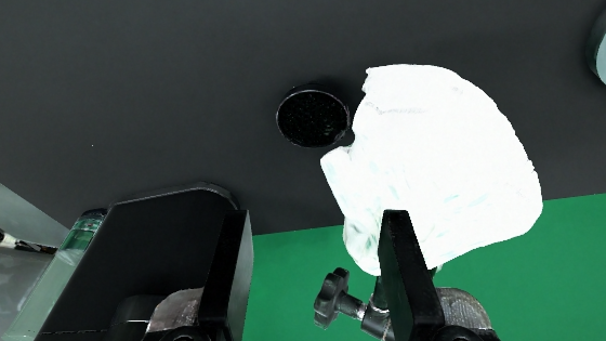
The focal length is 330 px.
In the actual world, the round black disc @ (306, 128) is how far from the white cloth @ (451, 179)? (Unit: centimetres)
22.2
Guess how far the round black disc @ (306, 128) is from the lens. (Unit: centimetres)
40.9
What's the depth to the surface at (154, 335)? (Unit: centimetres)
7.6
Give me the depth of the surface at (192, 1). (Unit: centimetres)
34.2
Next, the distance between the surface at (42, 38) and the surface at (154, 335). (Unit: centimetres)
45.2
